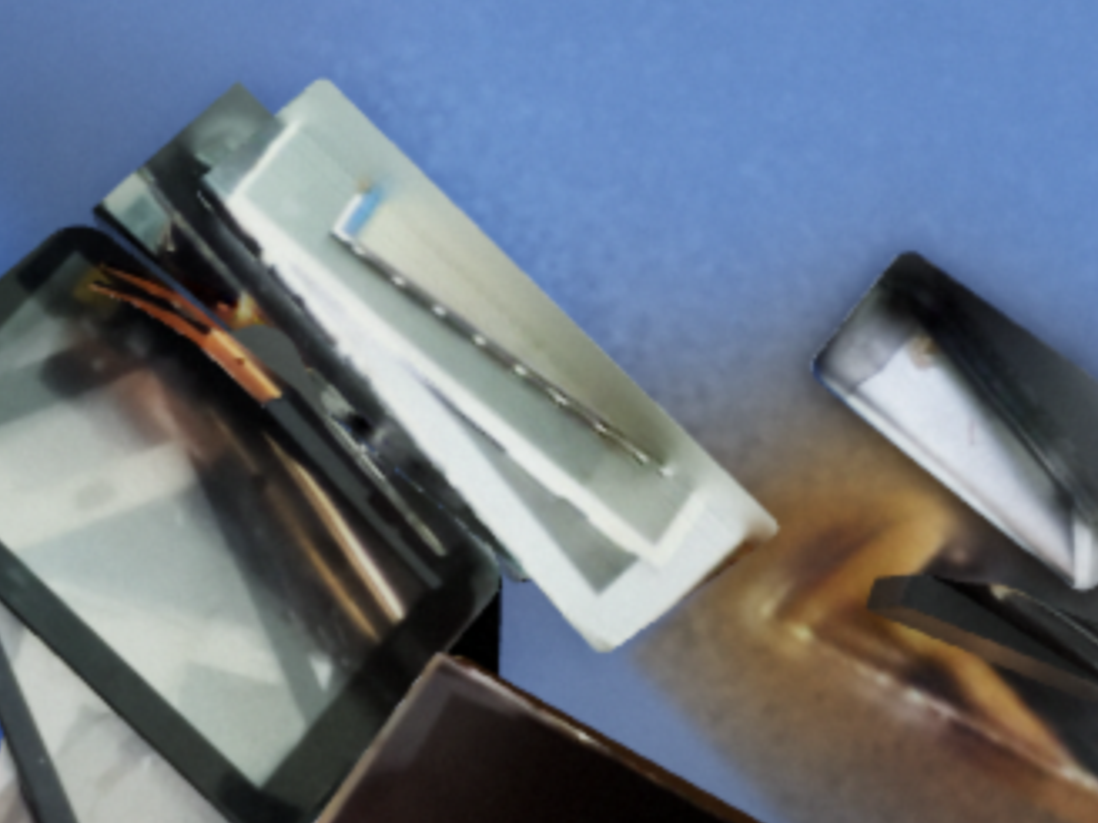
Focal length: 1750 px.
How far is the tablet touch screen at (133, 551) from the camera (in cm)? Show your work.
Real span ≈ 11.5 cm
Opposite edges: (44, 645), (290, 388)
Span in the image = √((290 - 44)² + (645 - 388)²) = 356 px
Distance from the camera = focal length × real span / span in the image = 1750 × 11.5 / 356 = 56.5 cm
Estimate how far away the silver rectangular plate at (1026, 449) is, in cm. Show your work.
Real span ≈ 6.3 cm
Opposite edges: (947, 485), (1055, 351)
Span in the image = √((1055 - 947)² + (485 - 351)²) = 172 px
Distance from the camera = focal length × real span / span in the image = 1750 × 6.3 / 172 = 64.1 cm
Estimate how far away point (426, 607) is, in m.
0.569
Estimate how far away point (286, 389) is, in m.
0.576
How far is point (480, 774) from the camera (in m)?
0.501
